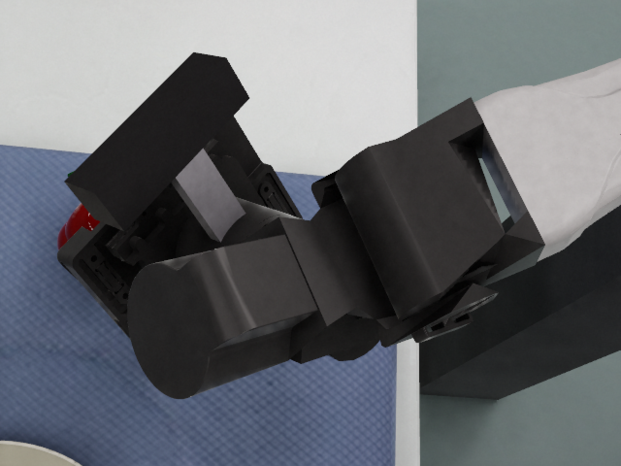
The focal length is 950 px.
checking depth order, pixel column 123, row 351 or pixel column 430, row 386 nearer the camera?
pixel column 123, row 351
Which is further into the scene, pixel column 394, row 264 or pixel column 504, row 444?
pixel column 504, row 444
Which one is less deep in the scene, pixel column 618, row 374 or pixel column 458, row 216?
pixel column 458, row 216
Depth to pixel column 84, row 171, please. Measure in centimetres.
about 42.3 cm
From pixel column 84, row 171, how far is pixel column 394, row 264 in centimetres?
about 14.6 cm
